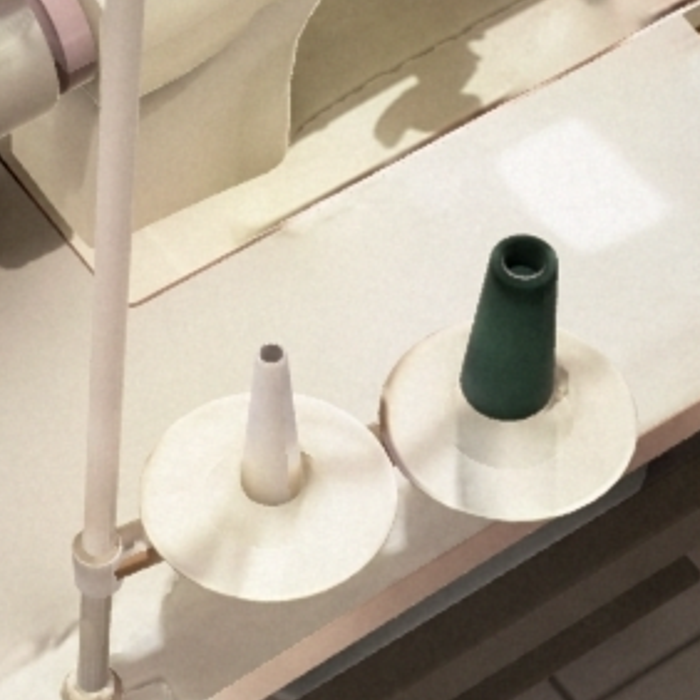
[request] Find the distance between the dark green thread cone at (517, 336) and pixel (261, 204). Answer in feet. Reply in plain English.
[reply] Straight-line distance, the dark green thread cone at (517, 336) to pixel (261, 204): 1.2 feet.
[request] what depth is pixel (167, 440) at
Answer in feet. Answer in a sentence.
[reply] Looking through the camera, pixel (167, 440) is about 4.8 feet away.
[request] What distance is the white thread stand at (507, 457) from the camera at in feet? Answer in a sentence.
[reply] The white thread stand at (507, 457) is at a depth of 4.8 feet.
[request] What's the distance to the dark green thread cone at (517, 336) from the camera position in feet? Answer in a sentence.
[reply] From where the picture was taken, the dark green thread cone at (517, 336) is about 4.7 feet away.
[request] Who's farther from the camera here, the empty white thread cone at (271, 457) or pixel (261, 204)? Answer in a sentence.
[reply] For the empty white thread cone at (271, 457) versus pixel (261, 204), the deeper object is pixel (261, 204).
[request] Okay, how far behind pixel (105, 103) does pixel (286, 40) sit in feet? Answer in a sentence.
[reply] The additional distance from the camera to pixel (286, 40), beyond pixel (105, 103), is 1.6 feet.
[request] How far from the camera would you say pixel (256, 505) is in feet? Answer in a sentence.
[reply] The distance from the camera to pixel (256, 505) is 4.7 feet.
